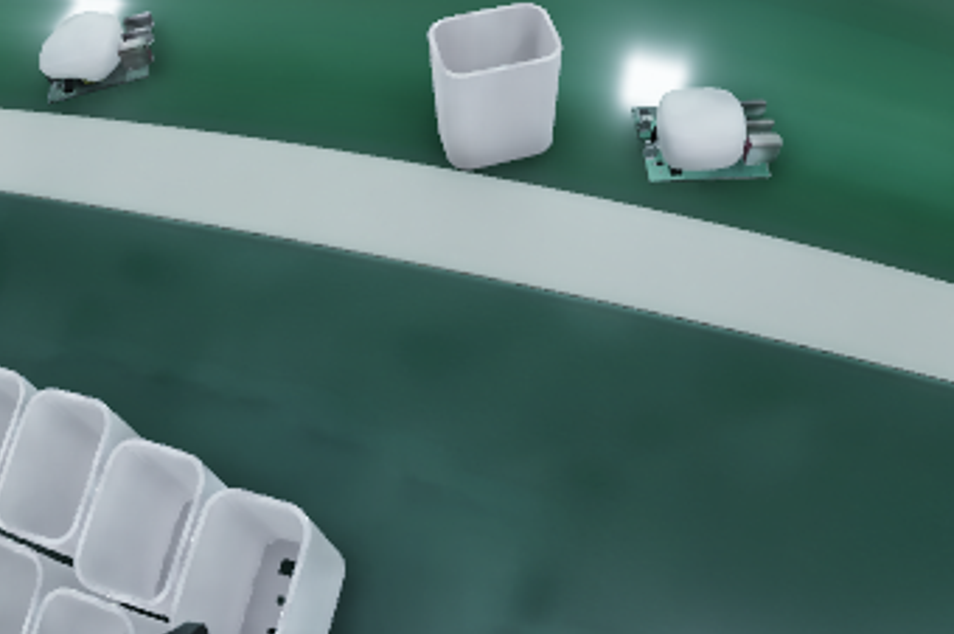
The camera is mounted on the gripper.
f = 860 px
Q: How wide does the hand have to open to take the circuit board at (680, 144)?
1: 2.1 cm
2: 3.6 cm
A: 2
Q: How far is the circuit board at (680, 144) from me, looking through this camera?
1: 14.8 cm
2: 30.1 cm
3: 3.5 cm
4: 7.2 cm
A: 2
